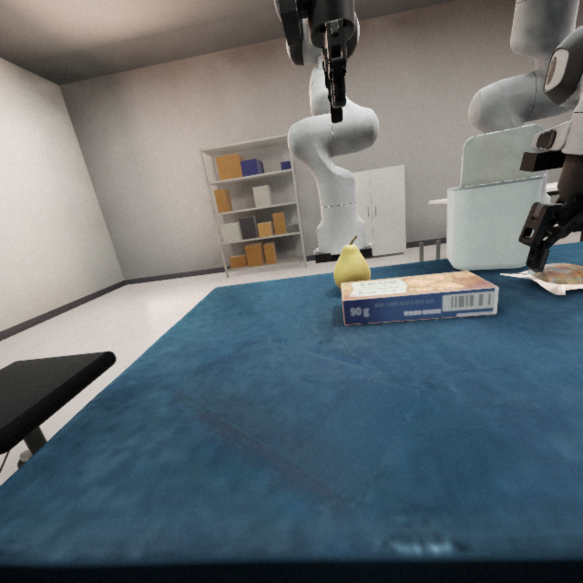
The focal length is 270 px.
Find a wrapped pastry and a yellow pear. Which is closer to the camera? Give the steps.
Wrapped pastry: pixel (564, 281), depth ≈ 40.0 cm
Yellow pear: pixel (348, 271), depth ≈ 50.5 cm
Compare the depths: 40.0 < 50.5
Closer to the camera: wrapped pastry
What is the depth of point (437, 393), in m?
0.244
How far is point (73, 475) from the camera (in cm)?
21.6
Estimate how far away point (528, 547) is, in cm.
13.6
